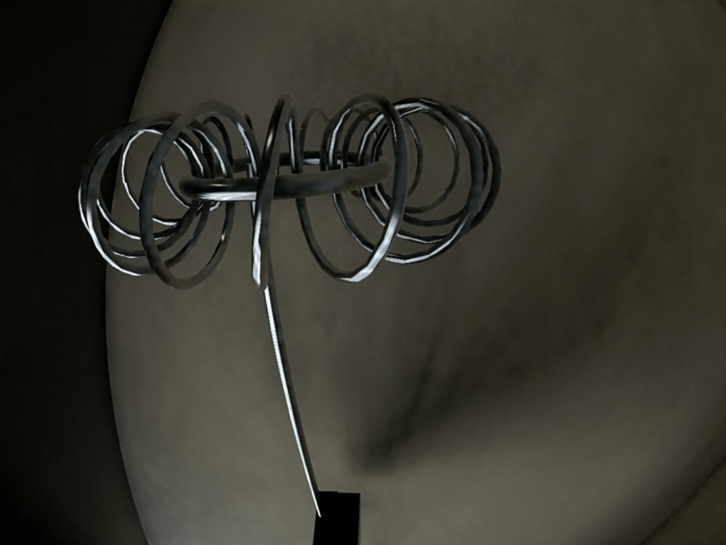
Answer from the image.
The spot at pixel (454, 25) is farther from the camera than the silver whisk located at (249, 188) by 38 millimeters.
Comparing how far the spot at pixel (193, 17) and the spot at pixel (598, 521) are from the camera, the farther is the spot at pixel (598, 521).
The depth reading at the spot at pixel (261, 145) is 75 millimeters.
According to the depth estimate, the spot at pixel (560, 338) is 92 millimeters from the camera.
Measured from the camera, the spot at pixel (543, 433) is 106 millimeters away.
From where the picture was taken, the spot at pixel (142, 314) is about 91 millimeters away.
